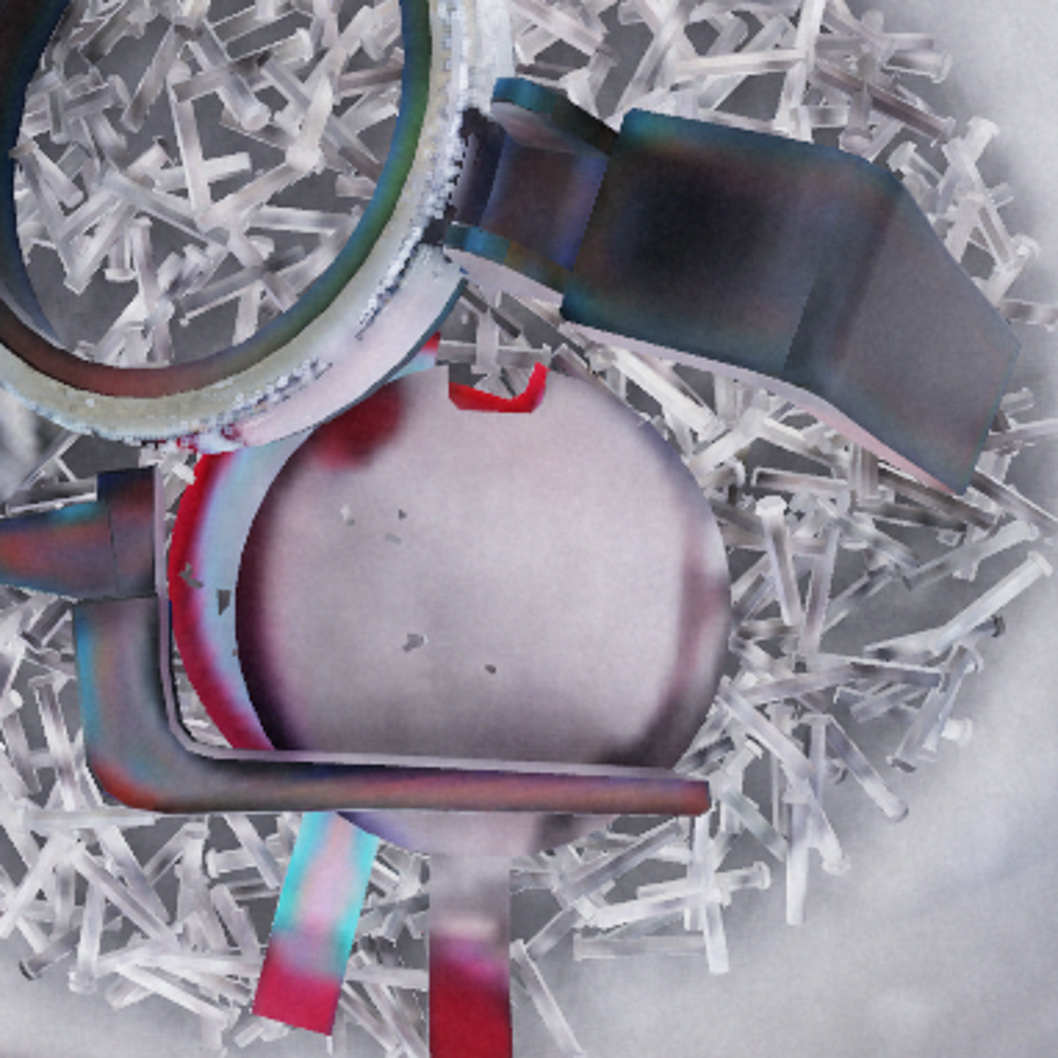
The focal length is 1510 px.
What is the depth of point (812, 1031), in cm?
19.7
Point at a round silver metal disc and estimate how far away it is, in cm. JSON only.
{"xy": [566, 580], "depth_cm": 18.4}
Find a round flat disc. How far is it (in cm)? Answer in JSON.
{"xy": [198, 538], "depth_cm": 18.3}
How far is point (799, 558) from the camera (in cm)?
19.0
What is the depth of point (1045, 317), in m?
0.185
